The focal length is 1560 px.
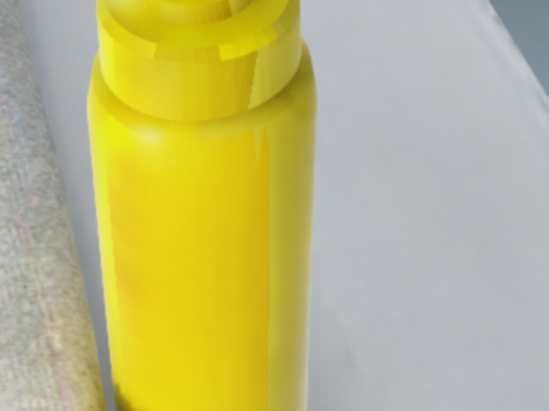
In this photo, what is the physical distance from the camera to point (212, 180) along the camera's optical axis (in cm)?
29.6

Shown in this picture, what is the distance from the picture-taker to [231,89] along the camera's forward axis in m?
0.287

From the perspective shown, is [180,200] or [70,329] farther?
[70,329]

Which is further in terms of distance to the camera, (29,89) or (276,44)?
(29,89)

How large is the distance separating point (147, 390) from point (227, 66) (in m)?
0.091

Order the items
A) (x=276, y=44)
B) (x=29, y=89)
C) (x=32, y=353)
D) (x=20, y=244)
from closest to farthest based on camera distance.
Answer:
(x=276, y=44) < (x=32, y=353) < (x=20, y=244) < (x=29, y=89)

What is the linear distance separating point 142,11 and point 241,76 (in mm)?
22

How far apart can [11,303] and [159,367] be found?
0.173ft

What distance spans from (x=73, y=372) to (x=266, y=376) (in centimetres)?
4.7

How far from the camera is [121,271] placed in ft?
1.057

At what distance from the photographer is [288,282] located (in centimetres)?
32.8

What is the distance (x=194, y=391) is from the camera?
0.338 meters

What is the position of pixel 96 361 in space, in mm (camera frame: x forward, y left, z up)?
(373, 42, -37)

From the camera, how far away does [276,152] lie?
30.0cm

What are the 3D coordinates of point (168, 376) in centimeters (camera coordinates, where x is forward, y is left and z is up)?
(33.7, 2.3, -3.7)

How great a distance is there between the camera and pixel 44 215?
1.298 feet

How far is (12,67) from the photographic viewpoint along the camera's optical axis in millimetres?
442
